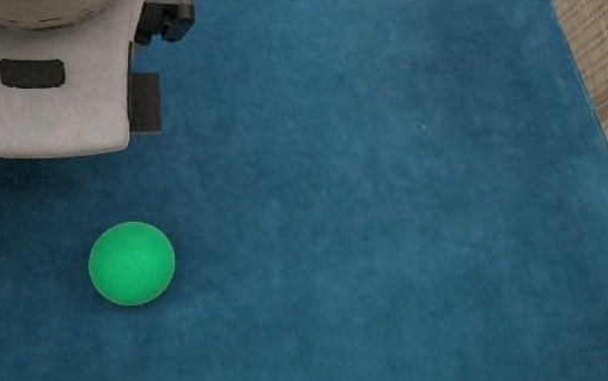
(1) what depth is point (6, 12) at
Give it in cm.
Solution: 17.9
(2) what depth is point (147, 296) at
Give it in cm.
Solution: 42.3
(3) what depth is the green ball located at (143, 251) at
Give it in cm.
Solution: 41.3
(4) what depth is point (40, 137) at
Give it in cm.
Solution: 21.1
(5) what depth is point (123, 141) at
Give it in cm.
Solution: 22.2
